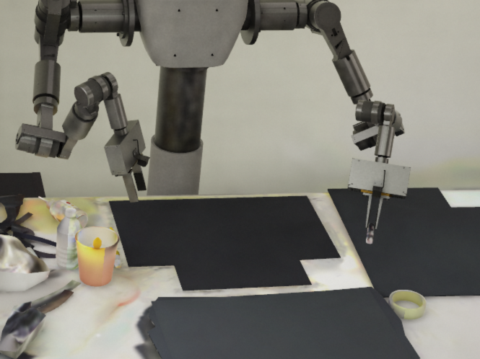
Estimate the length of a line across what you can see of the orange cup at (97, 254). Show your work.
Actual size: about 16.0 cm
Edges: (97, 226), (97, 286)
Size in pixels = 286 - 226 = 60 px
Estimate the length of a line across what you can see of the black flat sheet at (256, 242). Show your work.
Actual size: about 60.2 cm
Edges: (122, 246), (332, 240)
Size in pixels = sqrt((332 - 122)^2 + (246 - 240)^2) = 210 px
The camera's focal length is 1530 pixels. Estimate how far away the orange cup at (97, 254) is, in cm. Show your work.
Depth = focal length * actual size / size in pixels = 1530 * 16.0 / 60 = 408.0 cm
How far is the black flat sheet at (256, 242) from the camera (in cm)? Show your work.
Depth = focal length * actual size / size in pixels = 1530 * 60.2 / 210 = 438.6 cm
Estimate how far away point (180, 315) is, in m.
3.940
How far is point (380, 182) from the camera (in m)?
4.269
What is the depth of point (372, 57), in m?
5.834
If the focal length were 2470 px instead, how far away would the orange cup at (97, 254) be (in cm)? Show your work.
Depth = focal length * actual size / size in pixels = 2470 * 16.0 / 60 = 658.7 cm
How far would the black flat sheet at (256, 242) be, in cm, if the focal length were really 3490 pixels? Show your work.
Depth = focal length * actual size / size in pixels = 3490 * 60.2 / 210 = 1000.5 cm
